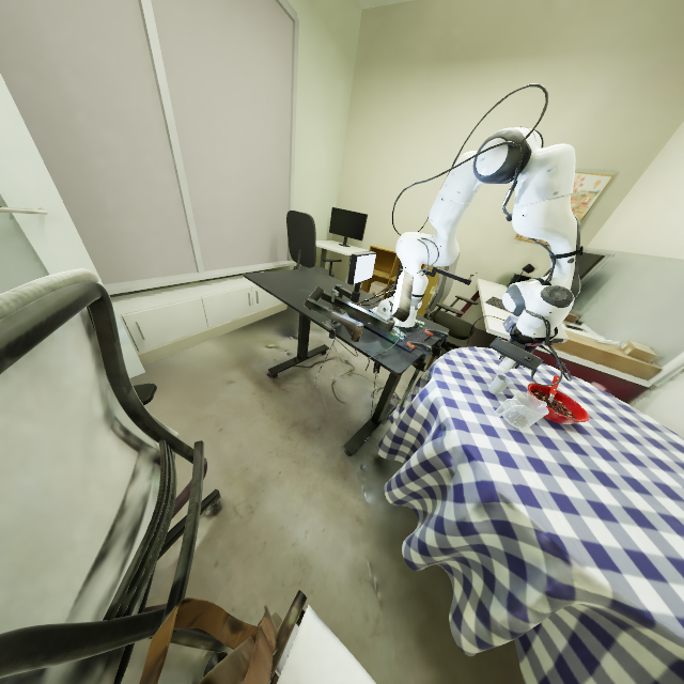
Prompt: If I'm looking through this camera, how far away is the red bowl at (550,416), in inches? Round it.
Response: Estimated at 25 inches.

Prompt: Could you check if the point at (309,373) is closer to the camera than 30 inches? Write 1 for yes and 0 for no.
Response: 0

Prompt: camera to the point at (534,655) distance pls
I need it in inches. Round it.
Response: 20 inches from the camera.

